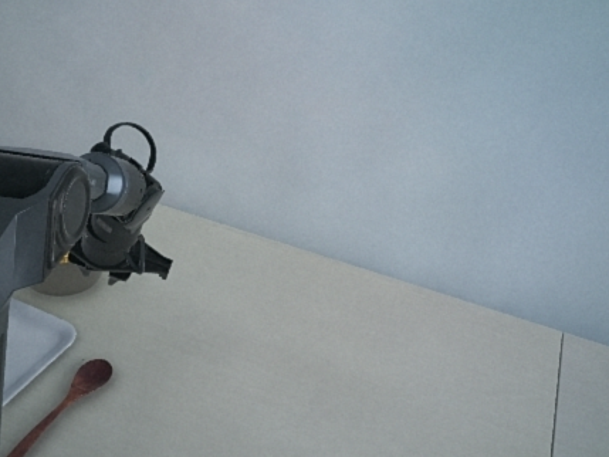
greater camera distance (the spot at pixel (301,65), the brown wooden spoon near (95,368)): spot at pixel (301,65)
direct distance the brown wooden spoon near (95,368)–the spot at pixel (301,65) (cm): 50.5
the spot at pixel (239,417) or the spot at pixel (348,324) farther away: spot at pixel (348,324)
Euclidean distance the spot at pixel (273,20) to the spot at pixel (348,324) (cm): 44.6
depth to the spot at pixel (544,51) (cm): 91.5
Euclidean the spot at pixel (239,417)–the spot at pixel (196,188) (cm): 46.2
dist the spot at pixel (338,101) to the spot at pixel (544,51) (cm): 28.1
